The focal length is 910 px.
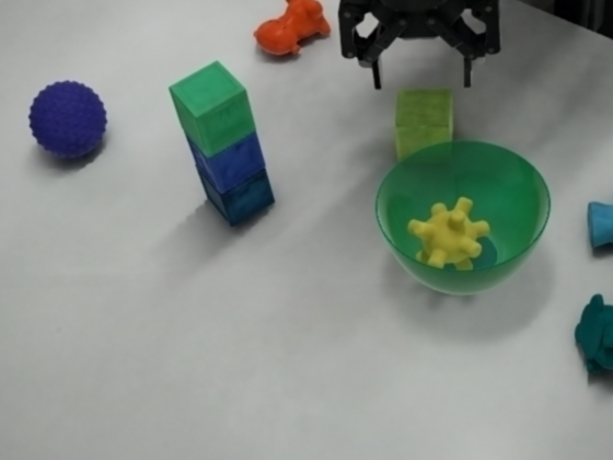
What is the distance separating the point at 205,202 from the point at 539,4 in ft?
4.825

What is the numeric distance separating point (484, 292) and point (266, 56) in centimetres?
42.1

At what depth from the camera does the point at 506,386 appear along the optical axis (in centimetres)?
78.7

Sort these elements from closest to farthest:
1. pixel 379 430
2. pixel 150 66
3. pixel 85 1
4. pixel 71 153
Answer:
pixel 379 430, pixel 71 153, pixel 150 66, pixel 85 1

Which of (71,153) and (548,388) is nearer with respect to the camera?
(548,388)

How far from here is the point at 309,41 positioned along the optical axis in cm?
109.9

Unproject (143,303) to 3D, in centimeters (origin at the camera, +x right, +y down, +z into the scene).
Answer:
(-16.1, 7.3, 89.6)

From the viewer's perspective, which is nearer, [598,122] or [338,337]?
[338,337]

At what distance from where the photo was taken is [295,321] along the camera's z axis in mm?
858

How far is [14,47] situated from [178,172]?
1.145 feet

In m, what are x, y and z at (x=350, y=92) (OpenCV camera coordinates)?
(0.050, -0.156, 1.034)

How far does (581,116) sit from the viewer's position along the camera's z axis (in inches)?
37.80

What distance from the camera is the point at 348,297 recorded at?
34.07 inches

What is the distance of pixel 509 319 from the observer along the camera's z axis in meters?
0.826

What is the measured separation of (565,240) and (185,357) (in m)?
0.374

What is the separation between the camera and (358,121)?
1.005 meters

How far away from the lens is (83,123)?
991 millimetres
